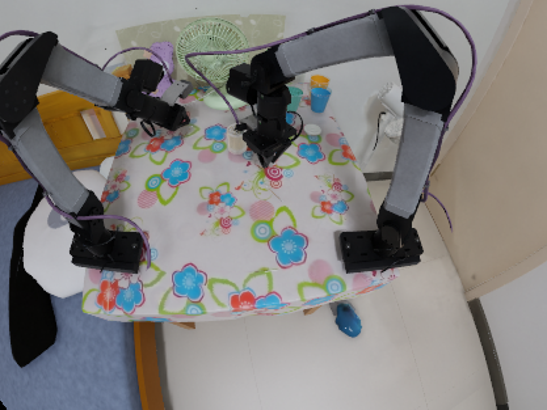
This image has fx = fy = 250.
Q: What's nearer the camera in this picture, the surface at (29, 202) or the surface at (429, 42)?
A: The surface at (429, 42).
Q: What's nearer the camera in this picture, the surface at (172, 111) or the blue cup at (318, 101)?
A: The surface at (172, 111).
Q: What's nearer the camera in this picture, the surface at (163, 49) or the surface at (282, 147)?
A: The surface at (282, 147).
